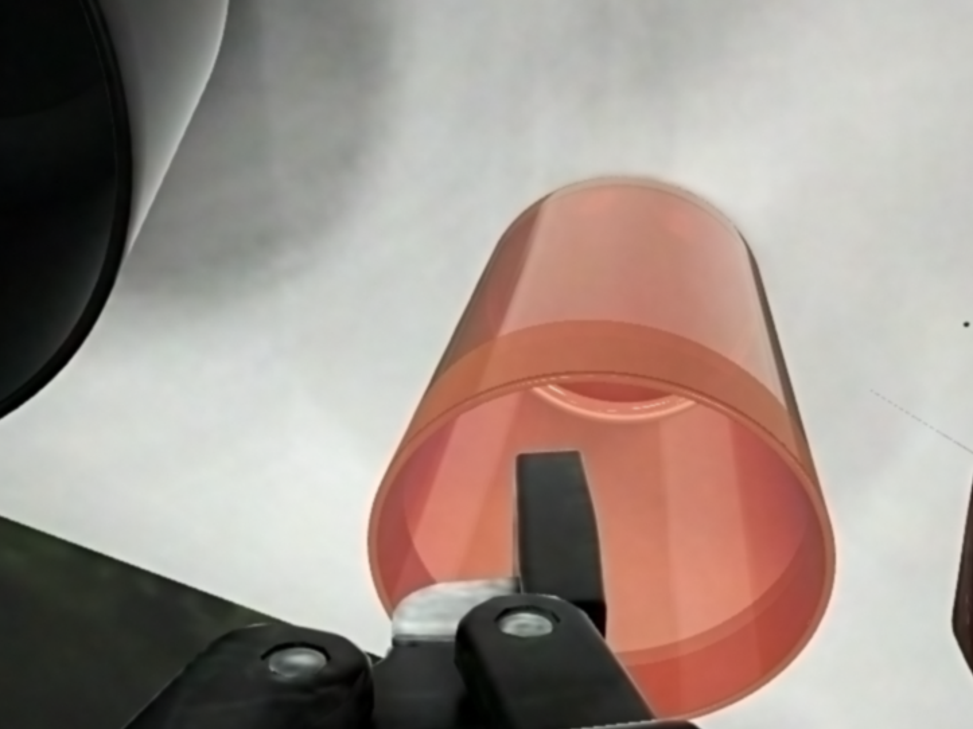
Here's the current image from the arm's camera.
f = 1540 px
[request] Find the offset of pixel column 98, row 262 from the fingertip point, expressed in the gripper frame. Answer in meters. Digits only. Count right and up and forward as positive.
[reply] [-0.094, 0.008, 0.084]
